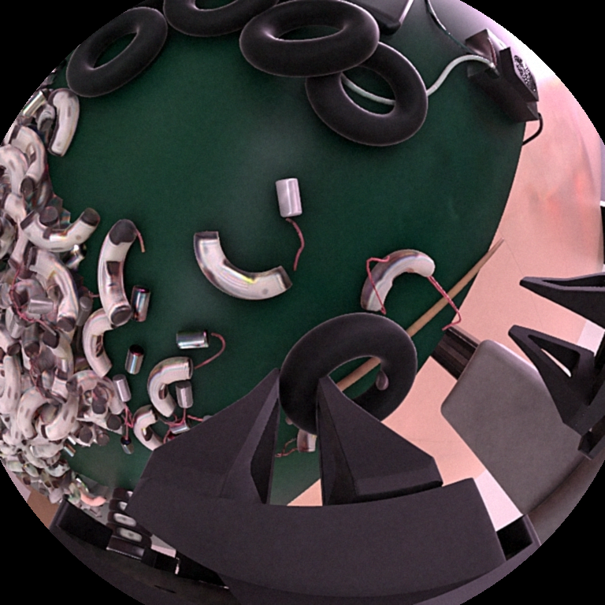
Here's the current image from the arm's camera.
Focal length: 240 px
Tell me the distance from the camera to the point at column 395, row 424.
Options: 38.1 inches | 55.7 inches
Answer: 55.7 inches
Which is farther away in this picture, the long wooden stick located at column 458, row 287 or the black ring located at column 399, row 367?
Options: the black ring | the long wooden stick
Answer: the long wooden stick
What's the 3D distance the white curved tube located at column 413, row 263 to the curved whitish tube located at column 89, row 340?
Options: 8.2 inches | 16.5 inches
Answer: 8.2 inches
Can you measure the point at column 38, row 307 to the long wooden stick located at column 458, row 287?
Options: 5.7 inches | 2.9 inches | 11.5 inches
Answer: 11.5 inches
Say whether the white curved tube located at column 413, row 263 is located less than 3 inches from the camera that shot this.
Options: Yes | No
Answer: No
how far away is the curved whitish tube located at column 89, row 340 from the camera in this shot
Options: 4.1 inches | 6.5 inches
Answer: 4.1 inches
